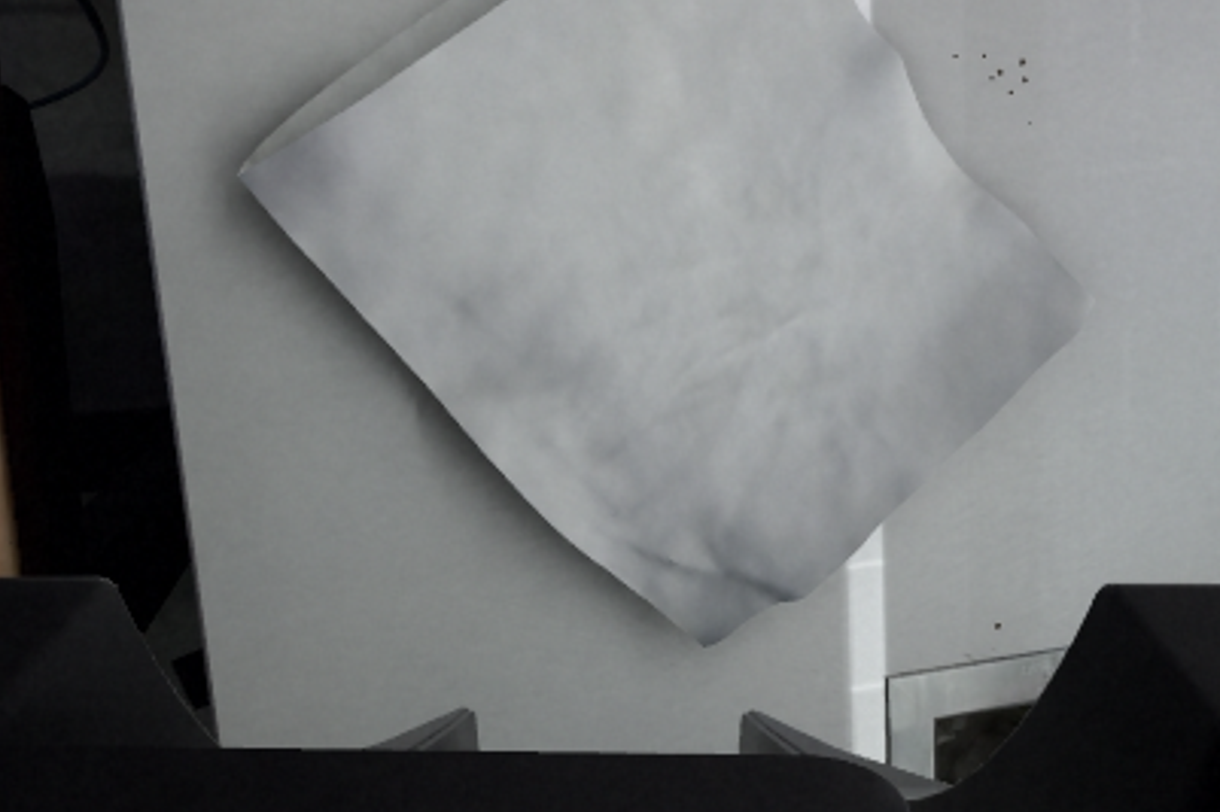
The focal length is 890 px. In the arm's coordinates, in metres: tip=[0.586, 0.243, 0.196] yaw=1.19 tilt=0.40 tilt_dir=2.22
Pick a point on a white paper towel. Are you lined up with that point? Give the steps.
White paper towel: at (600, 263)
Going straight down, the gripper lands at: (526, 519)
Error right in the picture ~ 0.020 m
Error up in the picture ~ 0.075 m
Picture right, in the arm's axes = (cos(yaw), sin(yaw)) = (cos(1.19), sin(1.19)) = (0.372, 0.928)
Picture up, in the arm's axes = (-sin(yaw), cos(yaw)) = (-0.928, 0.372)
Move = error right * picture right + error up * picture up = 0.020 * (0.372, 0.928) + 0.075 * (-0.928, 0.372) = (-0.062, 0.046) m
New position = tip + move = (0.586, 0.243) + (-0.062, 0.046) = (0.524, 0.289) m
Distance to move = sqrt((-0.062)**2 + 0.046**2) = 0.077 m
Lined up (within 0.02 m)? 0.077 >= 0.02, so no
